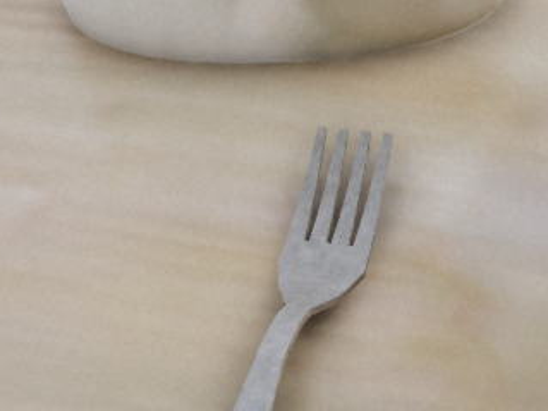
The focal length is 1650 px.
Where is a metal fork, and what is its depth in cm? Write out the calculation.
Pixel: (301, 291)
Edge pixels: (278, 261), (357, 285)
Size in the image = √((357 - 278)² + (285 - 261)²) = 83 px
Actual size ≈ 2.4 cm
Depth = focal length × actual size / size in the image = 1650 × 2.4 / 83 = 47.7 cm
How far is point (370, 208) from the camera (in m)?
0.46
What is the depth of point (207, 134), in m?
0.50
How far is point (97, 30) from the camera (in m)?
0.54
